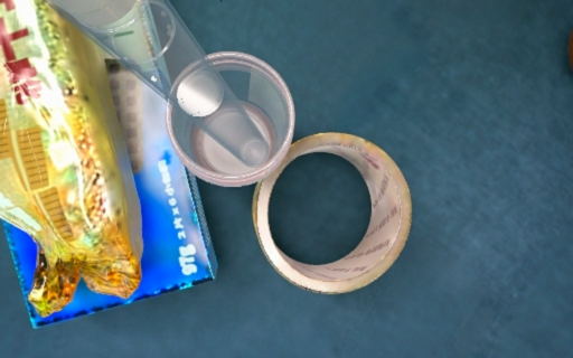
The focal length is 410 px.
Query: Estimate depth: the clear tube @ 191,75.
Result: 120 mm
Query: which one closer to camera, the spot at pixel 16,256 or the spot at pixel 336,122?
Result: the spot at pixel 16,256
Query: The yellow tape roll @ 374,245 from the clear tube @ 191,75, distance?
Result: 174 mm
